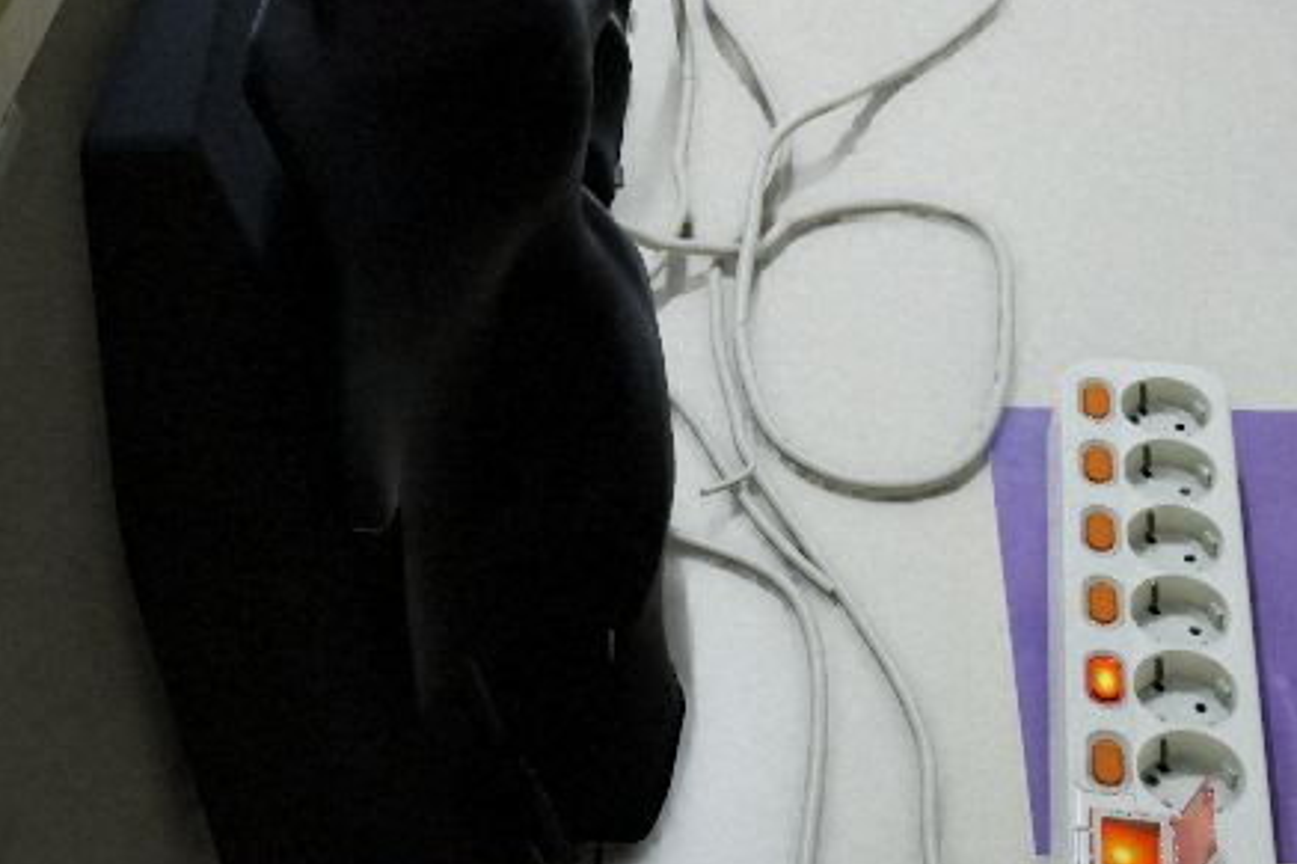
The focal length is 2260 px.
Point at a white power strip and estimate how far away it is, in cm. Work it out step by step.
Position in the image: (1129, 527)
Endpoints: (1048, 709), (1261, 706)
Apparent size = √((1261 − 1048)² + (709 − 706)²) = 213 px
Physical size ≈ 8.3 cm
Depth = focal length × physical size ÷ apparent size = 2260 × 8.3 ÷ 213 = 88.1 cm
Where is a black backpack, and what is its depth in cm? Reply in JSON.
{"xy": [434, 669], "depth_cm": 79.7}
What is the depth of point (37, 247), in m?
0.652
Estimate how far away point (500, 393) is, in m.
0.835
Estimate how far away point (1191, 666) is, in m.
0.910
